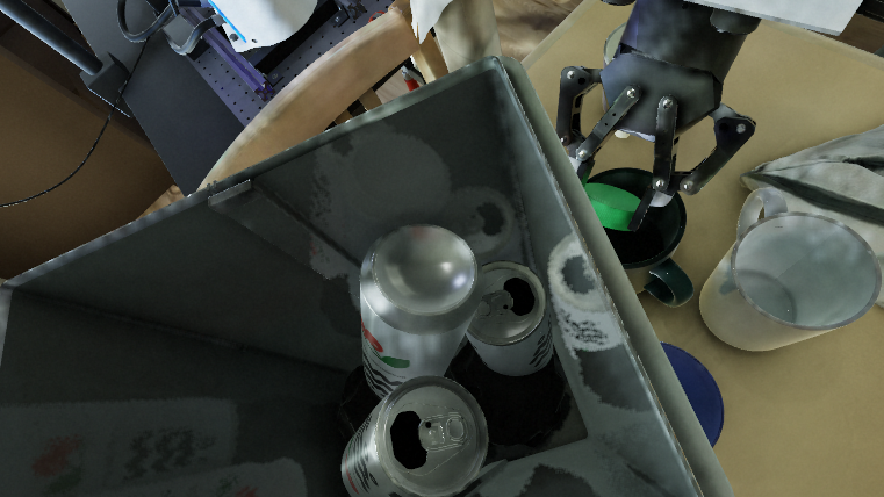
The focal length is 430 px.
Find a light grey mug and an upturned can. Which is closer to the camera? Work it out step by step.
Light grey mug: pixel (810, 282), depth ≈ 36.8 cm
Upturned can: pixel (407, 305), depth ≈ 18.3 cm
Comparison: 18.3 < 36.8
Answer: upturned can
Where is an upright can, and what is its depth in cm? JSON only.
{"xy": [517, 318], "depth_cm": 25.2}
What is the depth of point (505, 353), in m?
0.26
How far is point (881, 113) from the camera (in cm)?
44.0
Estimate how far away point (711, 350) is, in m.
0.41
